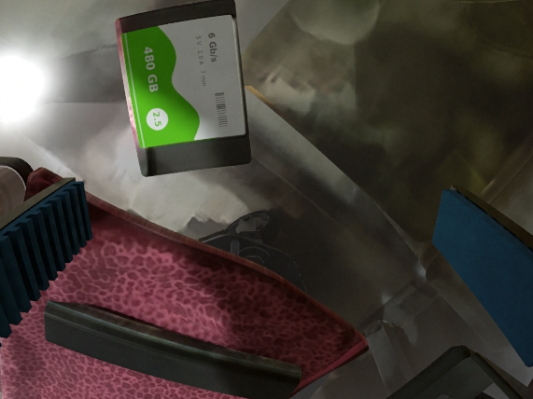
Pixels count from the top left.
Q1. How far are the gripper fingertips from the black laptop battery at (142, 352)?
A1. approx 20.6 cm

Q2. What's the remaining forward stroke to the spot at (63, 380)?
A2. Roughly 12.2 cm.

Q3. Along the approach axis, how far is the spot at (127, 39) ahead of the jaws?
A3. That'd be 12.1 cm.

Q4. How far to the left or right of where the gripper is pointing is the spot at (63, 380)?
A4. For the spot at (63, 380): 20.2 cm left.

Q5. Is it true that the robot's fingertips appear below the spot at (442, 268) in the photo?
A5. No.

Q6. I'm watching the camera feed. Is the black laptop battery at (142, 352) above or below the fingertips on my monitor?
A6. In the frame, the black laptop battery at (142, 352) is below the fingertips.

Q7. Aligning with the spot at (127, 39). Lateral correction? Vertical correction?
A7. That's 7.8 cm left and 5.8 cm up.

